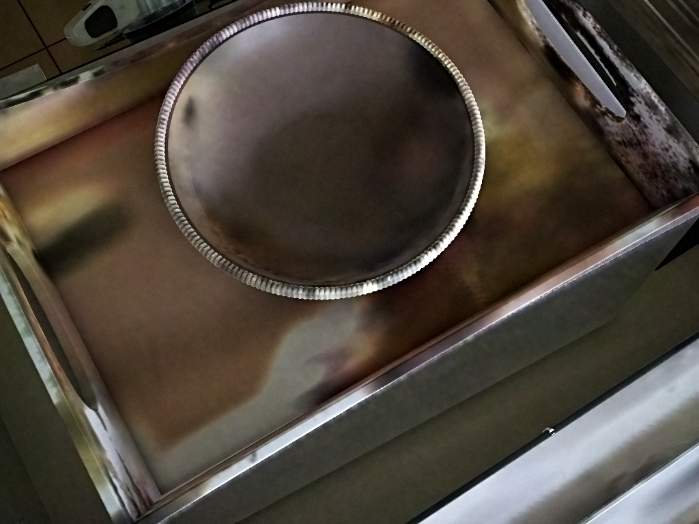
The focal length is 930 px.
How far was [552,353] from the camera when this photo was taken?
3.379 feet

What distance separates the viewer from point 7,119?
0.734 meters

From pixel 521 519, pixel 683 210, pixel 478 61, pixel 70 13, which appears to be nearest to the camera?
pixel 521 519

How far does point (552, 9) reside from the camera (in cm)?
100.5

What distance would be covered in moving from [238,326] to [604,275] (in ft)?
1.022

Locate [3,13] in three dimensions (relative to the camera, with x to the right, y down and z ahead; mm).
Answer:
(-862, -618, 2316)

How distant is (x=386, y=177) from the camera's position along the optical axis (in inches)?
29.48

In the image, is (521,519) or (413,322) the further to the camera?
(413,322)

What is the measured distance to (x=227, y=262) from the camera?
66.8cm

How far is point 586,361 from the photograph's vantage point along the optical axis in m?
1.026

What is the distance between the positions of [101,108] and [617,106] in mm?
437

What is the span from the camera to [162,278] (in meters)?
0.728

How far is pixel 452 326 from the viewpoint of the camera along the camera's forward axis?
0.714 meters

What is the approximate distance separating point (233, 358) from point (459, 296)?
18.1 centimetres

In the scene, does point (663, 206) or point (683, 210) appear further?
point (663, 206)

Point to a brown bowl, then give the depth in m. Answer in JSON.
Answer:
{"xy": [357, 165], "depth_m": 0.753}

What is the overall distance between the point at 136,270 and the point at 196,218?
0.076m

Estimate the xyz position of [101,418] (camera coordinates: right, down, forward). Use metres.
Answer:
(-0.175, 0.110, 0.655)
